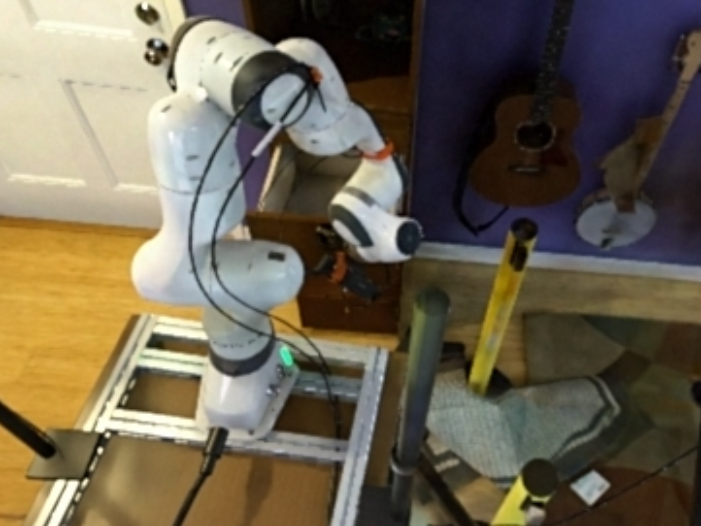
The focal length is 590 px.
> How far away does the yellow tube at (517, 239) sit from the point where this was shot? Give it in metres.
~1.28 meters
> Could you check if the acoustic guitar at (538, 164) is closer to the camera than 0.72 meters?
no
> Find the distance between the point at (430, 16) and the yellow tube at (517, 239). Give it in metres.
~0.75 meters
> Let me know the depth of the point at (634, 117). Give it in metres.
~1.77 meters
